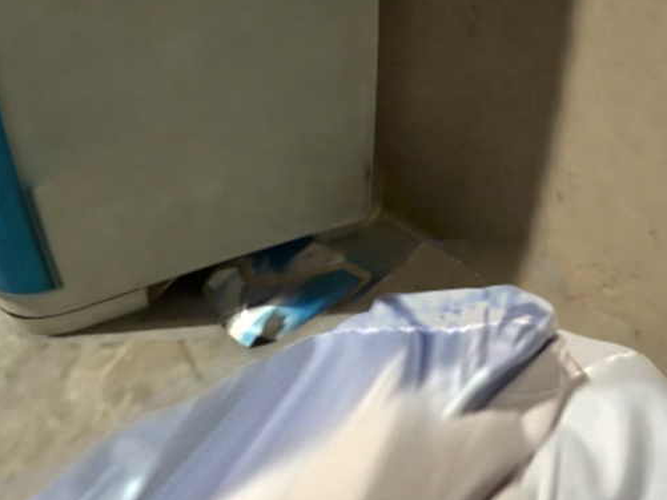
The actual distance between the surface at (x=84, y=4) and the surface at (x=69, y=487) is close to 285 millimeters.
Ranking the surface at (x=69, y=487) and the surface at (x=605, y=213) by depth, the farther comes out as the surface at (x=605, y=213).
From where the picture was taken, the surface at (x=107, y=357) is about 326 millimeters away.
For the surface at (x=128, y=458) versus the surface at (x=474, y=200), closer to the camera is the surface at (x=128, y=458).
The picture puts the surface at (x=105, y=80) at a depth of 275 millimeters.
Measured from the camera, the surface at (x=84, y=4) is 244 millimeters away.
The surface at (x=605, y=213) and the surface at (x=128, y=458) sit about 347 millimeters from each other.
